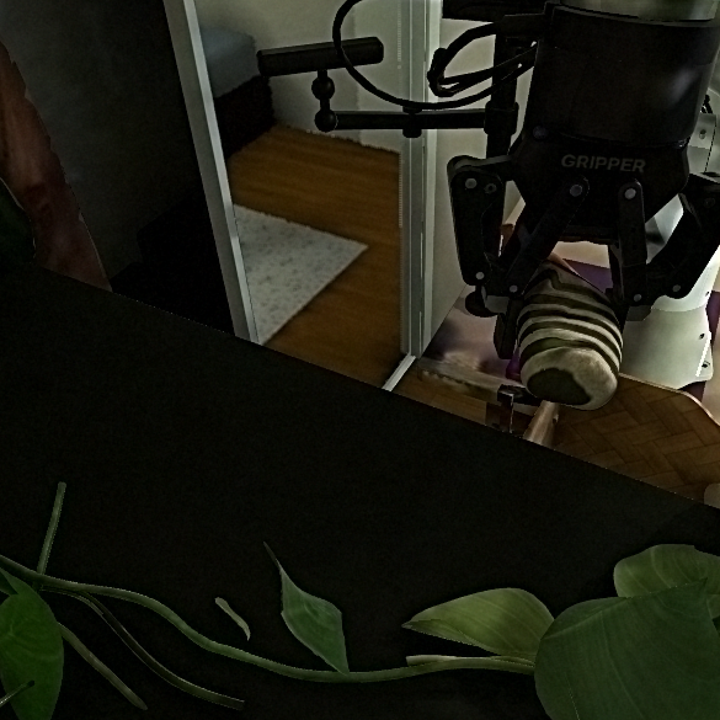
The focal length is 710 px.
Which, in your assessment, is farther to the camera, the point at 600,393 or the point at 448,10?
the point at 448,10

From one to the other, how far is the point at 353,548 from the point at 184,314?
189.7 cm

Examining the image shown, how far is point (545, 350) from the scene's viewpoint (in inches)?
12.85

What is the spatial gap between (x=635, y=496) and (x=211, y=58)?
1.126 m

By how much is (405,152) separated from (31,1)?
1005 millimetres

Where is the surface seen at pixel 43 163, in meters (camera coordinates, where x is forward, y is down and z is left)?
(1.259, -0.347, 0.557)

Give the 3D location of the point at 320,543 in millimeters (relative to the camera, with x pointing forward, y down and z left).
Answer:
(364, 95, 20)

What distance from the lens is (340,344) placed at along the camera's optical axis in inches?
81.12

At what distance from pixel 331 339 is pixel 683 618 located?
1.759m

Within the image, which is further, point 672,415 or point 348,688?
point 672,415

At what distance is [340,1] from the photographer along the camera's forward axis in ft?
5.030

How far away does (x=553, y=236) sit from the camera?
0.333 m

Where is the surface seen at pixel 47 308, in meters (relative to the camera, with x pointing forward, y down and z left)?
(0.525, -0.038, 0.230)

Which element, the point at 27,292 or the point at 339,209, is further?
the point at 339,209

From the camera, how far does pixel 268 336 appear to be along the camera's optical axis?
169.3cm

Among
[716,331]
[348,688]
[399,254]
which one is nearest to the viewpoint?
[348,688]

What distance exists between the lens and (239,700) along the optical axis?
30.0 centimetres

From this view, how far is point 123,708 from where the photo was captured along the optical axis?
12.13 inches

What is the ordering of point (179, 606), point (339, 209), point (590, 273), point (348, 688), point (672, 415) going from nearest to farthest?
point (348, 688) < point (179, 606) < point (672, 415) < point (590, 273) < point (339, 209)

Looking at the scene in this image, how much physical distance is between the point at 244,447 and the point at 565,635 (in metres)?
0.219

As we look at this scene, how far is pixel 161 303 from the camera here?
206.0 cm

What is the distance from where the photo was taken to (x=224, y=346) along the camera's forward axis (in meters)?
0.484

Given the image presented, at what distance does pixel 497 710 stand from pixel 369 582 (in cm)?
8.2
